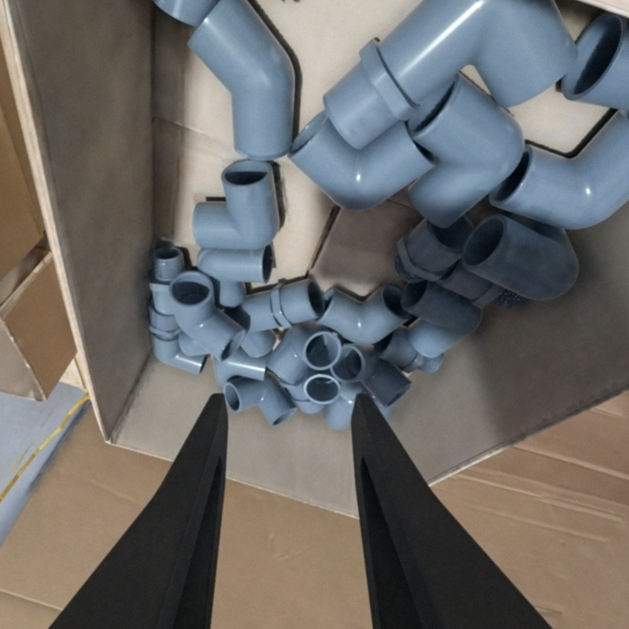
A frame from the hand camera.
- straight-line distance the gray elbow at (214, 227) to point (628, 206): 187 millimeters
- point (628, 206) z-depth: 180 millimeters
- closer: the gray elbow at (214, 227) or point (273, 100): point (273, 100)
